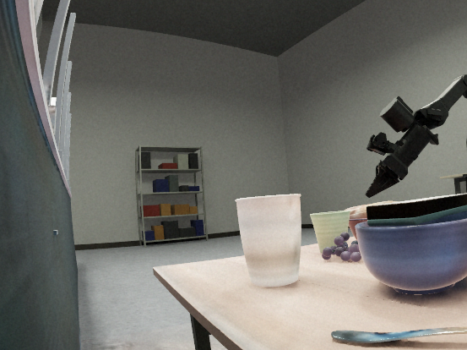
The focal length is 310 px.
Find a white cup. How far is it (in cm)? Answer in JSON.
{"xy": [270, 229], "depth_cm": 36.1}
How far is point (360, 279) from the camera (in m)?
0.36
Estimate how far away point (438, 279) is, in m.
0.24
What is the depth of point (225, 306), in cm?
29.8
